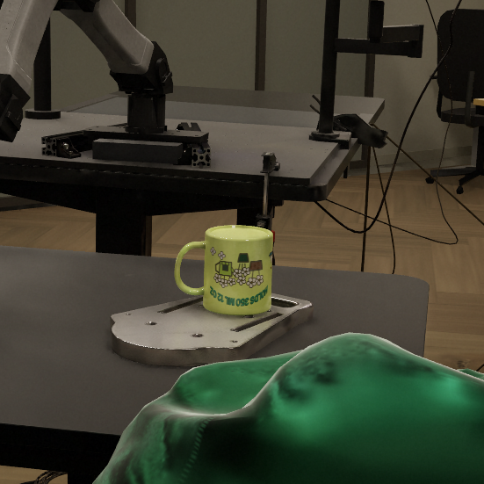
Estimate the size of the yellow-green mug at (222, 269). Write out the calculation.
Physical span ~ 12.1 cm
Opposite edges: (174, 268), (272, 271)
Apparent span = sqrt((272 - 174)**2 + (271 - 268)**2) = 98 px
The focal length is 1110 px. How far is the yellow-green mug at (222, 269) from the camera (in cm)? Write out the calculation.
Distance from the camera = focal length * physical span / apparent span = 1110 * 12.1 / 98 = 137.1 cm
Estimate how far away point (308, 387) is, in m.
0.601
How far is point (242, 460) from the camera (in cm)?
59.0
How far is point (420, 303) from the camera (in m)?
1.516
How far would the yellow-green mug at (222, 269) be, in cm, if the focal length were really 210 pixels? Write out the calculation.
Distance from the camera = focal length * physical span / apparent span = 210 * 12.1 / 98 = 25.9 cm
